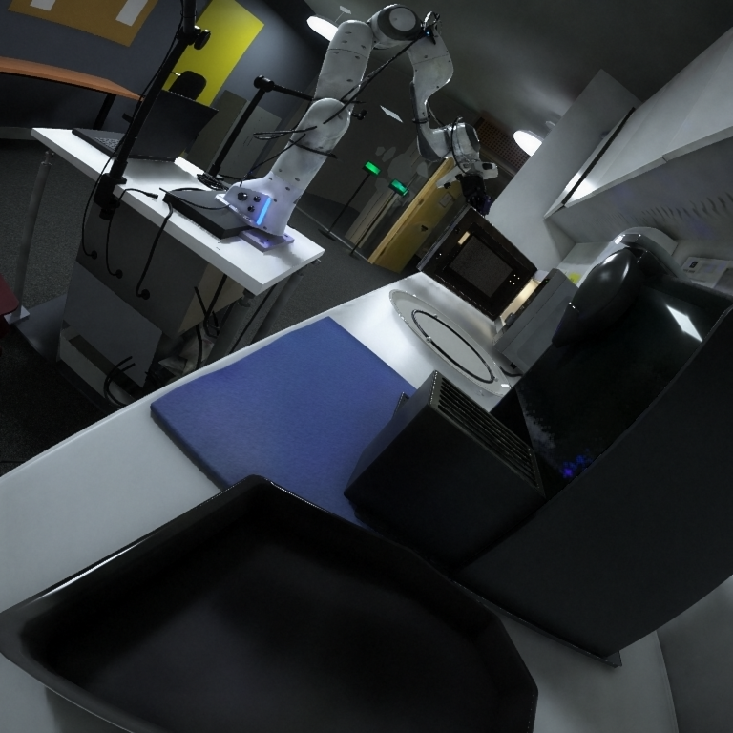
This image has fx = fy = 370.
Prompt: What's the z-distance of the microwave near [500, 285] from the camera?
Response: About 1.145 metres.

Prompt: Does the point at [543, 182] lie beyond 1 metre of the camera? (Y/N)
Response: Y

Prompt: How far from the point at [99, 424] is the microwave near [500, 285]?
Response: It's about 1.185 metres.

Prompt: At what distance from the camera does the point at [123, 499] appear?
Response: Maybe 0.128 metres.

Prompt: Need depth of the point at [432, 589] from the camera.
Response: Roughly 0.138 metres from the viewpoint.

